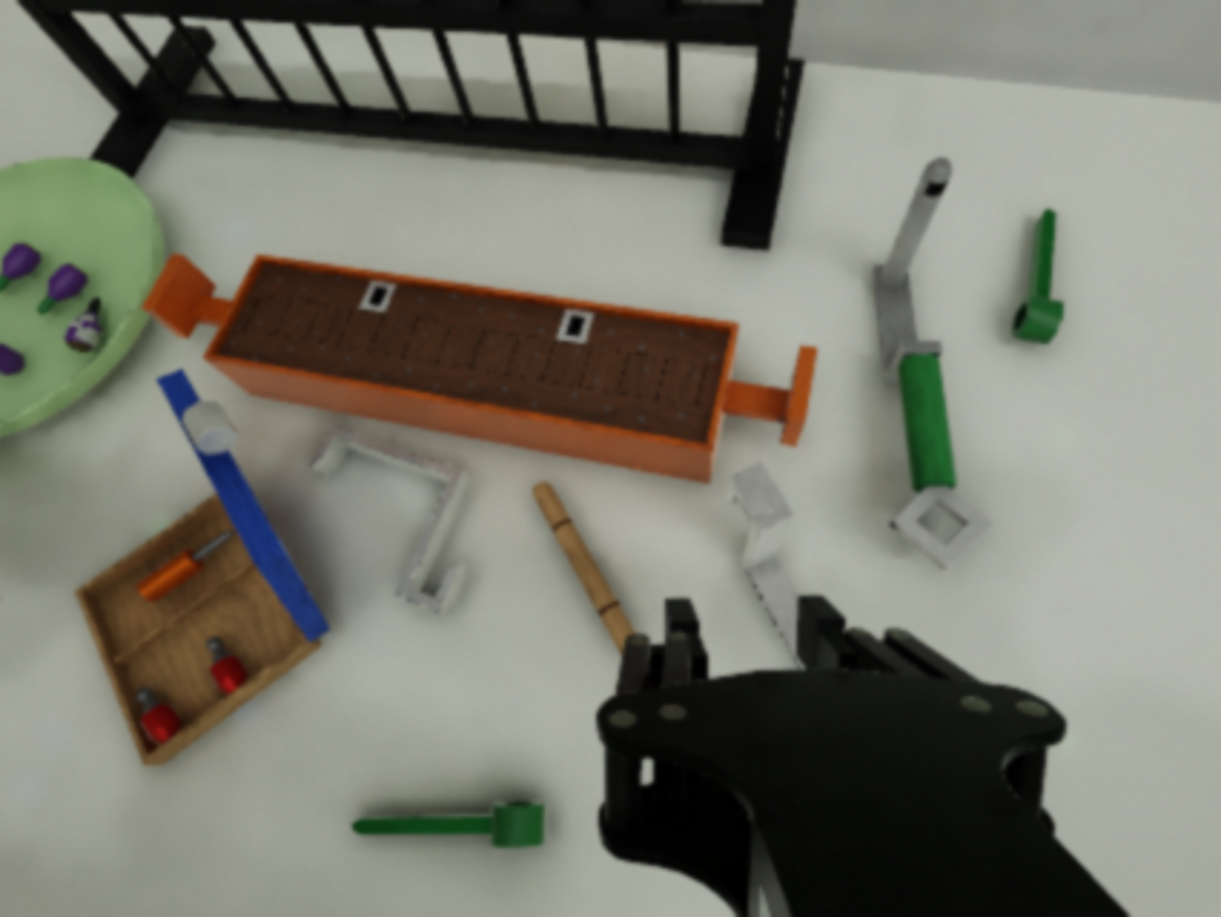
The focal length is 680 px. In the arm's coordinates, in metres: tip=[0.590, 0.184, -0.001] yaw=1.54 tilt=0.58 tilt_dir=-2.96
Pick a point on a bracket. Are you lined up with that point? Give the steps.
Bracket: pixel (772, 511)
Where the gripper would land: (728, 663)
Error right in the picture ≈ 0.018 m
Error up in the picture ≈ 0.046 m
Picture right, in the arm's axes = (cos(yaw), sin(yaw)) = (cos(1.54), sin(1.54)) = (0.031, 1.000)
Picture up, in the arm's axes = (-sin(yaw), cos(yaw)) = (-1.000, 0.031)
Move = error right × picture right + error up × picture up = 0.018 × (0.031, 1.000) + 0.046 × (-1.000, 0.031) = (-0.045, 0.019) m
New position = tip + move = (0.590, 0.184) + (-0.045, 0.019) = (0.545, 0.203) m
Length of the move = √((-0.045)² + 0.019²) = 0.049 m
Lined up (within 0.02 m)? 0.049 ≥ 0.02, so no
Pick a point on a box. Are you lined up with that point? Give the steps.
Box: pixel (176, 629)
Where the gripper would land: (728, 663)
Error right in the picture ≈ -0.257 m
Error up in the picture ≈ 0.024 m
Picture right, in the arm's axes = (cos(yaw), sin(yaw)) = (cos(1.54), sin(1.54)) = (0.031, 1.000)
Picture up, in the arm's axes = (-sin(yaw), cos(yaw)) = (-1.000, 0.031)
Move = error right × picture right + error up × picture up = -0.257 × (0.031, 1.000) + 0.024 × (-1.000, 0.031) = (-0.032, -0.256) m
New position = tip + move = (0.590, 0.184) + (-0.032, -0.256) = (0.558, -0.072) m
Length of the move = √((-0.032)² + (-0.256)²) = 0.258 m
Lined up (within 0.02 m)? 0.258 ≥ 0.02, so no
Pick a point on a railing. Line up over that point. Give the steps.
Railing: pixel (769, 104)
Where the gripper would land: (728, 663)
Error right in the picture ≈ 0.041 m
Error up in the picture ≈ 0.252 m
Picture right, in the arm's axes = (cos(yaw), sin(yaw)) = (cos(1.54), sin(1.54)) = (0.031, 1.000)
Picture up, in the arm's axes = (-sin(yaw), cos(yaw)) = (-1.000, 0.031)
Move = error right × picture right + error up × picture up = 0.041 × (0.031, 1.000) + 0.252 × (-1.000, 0.031) = (-0.251, 0.049) m
New position = tip + move = (0.590, 0.184) + (-0.251, 0.049) = (0.339, 0.233) m
Length of the move = √((-0.251)² + 0.049²) = 0.256 m
Lined up already (within 0.02 m)? 0.256 ≥ 0.02, so no
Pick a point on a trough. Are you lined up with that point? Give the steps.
Trough: pixel (563, 348)
Where the gripper would land: (728, 663)
Error right in the picture ≈ -0.064 m
Error up in the picture ≈ 0.140 m
Picture right, in the arm's axes = (cos(yaw), sin(yaw)) = (cos(1.54), sin(1.54)) = (0.031, 1.000)
Picture up, in the arm's axes = (-sin(yaw), cos(yaw)) = (-1.000, 0.031)
Move = error right × picture right + error up × picture up = -0.064 × (0.031, 1.000) + 0.140 × (-1.000, 0.031) = (-0.142, -0.060) m
New position = tip + move = (0.590, 0.184) + (-0.142, -0.060) = (0.448, 0.124) m
Length of the move = √((-0.142)² + (-0.060)²) = 0.154 m
Lined up (within 0.02 m)? 0.154 ≥ 0.02, so no
